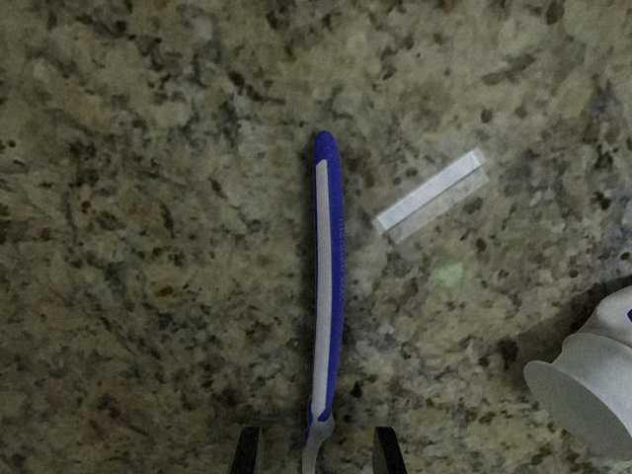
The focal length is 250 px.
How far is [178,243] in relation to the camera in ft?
0.319

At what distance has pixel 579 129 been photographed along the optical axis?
0.090 metres

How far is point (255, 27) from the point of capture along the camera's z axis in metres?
0.084

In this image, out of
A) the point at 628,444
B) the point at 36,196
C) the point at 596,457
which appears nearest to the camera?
the point at 628,444

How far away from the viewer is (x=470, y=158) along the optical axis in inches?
3.61

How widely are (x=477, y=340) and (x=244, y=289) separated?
0.330ft

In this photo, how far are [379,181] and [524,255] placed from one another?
0.216ft

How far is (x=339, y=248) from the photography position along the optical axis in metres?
0.086

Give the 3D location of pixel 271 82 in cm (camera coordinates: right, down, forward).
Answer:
(-1.6, -5.4, 8.7)

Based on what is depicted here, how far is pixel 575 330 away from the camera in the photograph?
10.5cm

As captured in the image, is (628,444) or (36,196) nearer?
(628,444)

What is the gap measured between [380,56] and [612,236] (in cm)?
11.4

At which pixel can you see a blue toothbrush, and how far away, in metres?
(331, 176), 0.081 metres

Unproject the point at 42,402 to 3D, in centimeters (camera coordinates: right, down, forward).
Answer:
(-12.2, 7.4, 11.1)

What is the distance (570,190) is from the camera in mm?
94

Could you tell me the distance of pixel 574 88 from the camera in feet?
0.287

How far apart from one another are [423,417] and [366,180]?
109 millimetres
